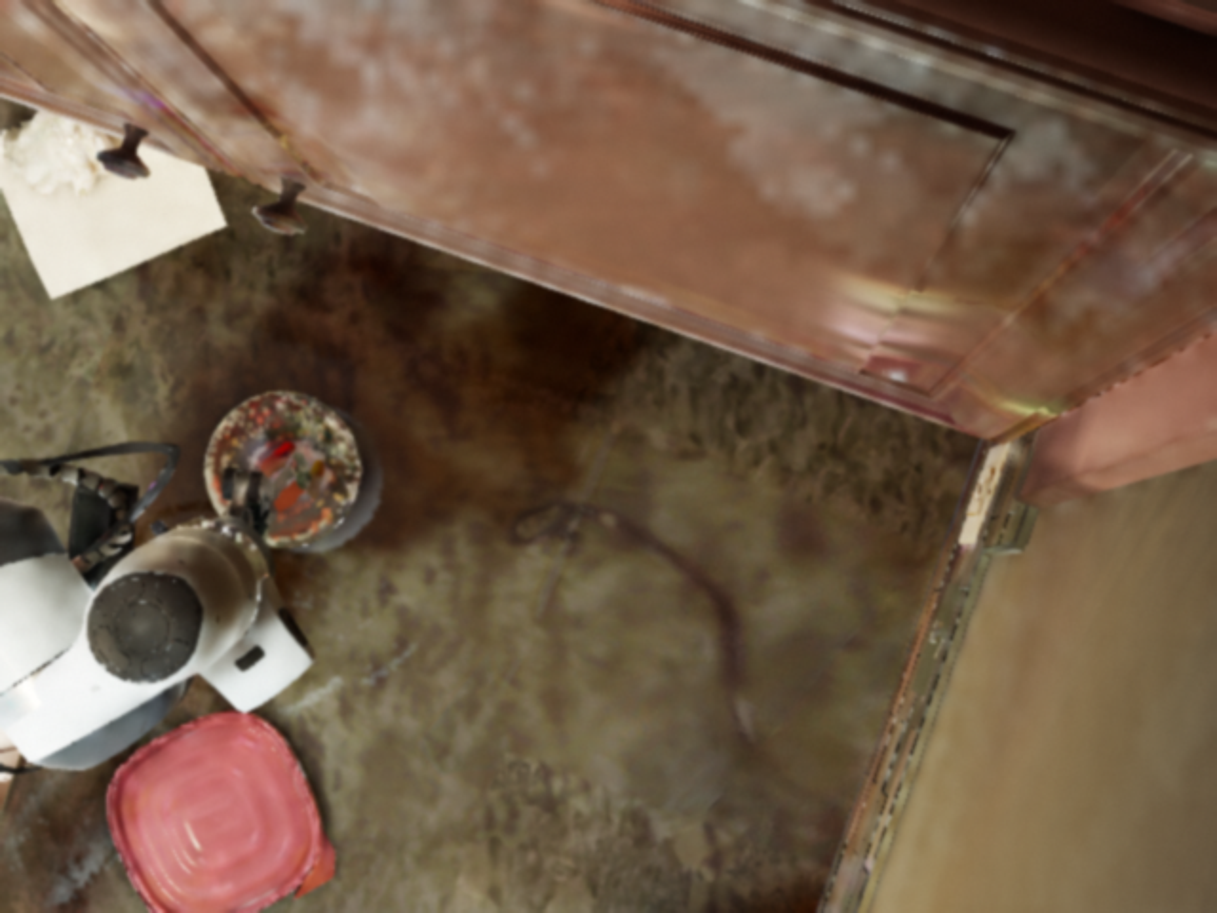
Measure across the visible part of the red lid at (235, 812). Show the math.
True span: about 16.0 cm
Endpoints: (120, 859), (309, 783)
Span in pixels = sqrt((309 - 120)^2 + (859 - 783)^2) = 204 px
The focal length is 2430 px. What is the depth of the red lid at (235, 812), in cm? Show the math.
Distance from the camera = focal length * true span / span in pixels = 2430 * 16.0 / 204 = 190.6 cm
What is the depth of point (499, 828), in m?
1.903
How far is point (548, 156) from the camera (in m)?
0.940
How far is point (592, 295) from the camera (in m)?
1.369
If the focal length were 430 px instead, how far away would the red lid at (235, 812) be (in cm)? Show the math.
Distance from the camera = focal length * true span / span in pixels = 430 * 16.0 / 204 = 33.7 cm
